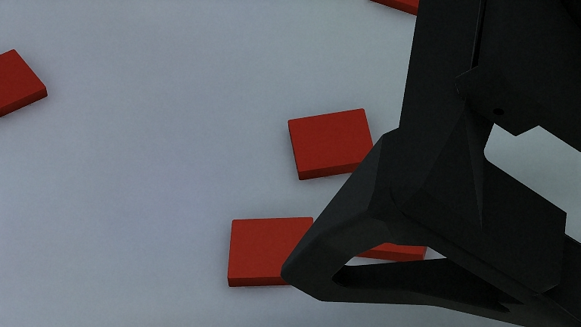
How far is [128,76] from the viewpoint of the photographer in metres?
0.74

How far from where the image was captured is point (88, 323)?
65.7 cm

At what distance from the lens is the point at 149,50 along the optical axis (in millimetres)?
750

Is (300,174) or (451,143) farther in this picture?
(300,174)

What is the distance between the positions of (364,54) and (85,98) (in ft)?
0.32

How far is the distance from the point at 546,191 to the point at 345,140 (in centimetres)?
6.8

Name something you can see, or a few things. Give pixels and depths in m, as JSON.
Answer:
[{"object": "red square tile", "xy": [340, 147], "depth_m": 0.698}]

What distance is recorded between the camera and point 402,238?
0.46 metres

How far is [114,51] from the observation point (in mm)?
751

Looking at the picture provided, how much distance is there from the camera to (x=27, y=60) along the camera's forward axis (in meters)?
0.75

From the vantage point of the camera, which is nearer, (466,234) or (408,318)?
(466,234)

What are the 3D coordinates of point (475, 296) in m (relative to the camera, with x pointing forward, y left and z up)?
(0.492, -0.043, -0.031)

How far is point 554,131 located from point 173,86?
0.30 meters

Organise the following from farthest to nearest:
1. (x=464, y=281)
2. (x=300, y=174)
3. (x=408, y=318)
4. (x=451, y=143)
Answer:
1. (x=300, y=174)
2. (x=408, y=318)
3. (x=464, y=281)
4. (x=451, y=143)

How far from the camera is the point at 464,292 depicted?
1.622ft

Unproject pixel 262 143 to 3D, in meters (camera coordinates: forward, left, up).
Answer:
(0.709, 0.009, 0.007)

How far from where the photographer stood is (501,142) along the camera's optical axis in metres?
0.70

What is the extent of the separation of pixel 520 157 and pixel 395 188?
0.828 ft
